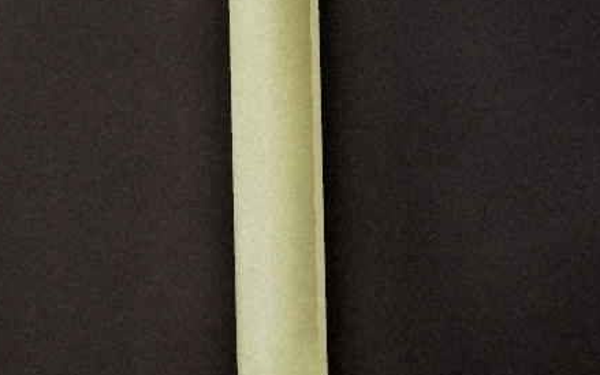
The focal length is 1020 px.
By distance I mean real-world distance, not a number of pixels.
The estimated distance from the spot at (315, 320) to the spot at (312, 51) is 2.4 cm.
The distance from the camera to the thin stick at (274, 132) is 8.9 cm.
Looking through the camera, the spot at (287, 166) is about 8.9 cm away.
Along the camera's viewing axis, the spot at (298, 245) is 8.9 cm out.
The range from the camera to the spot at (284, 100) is 8.9 cm.
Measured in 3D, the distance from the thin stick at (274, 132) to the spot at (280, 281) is 1.3 cm.
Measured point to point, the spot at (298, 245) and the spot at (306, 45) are 1.8 cm apart.
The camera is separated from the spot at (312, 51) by 9.1 cm.
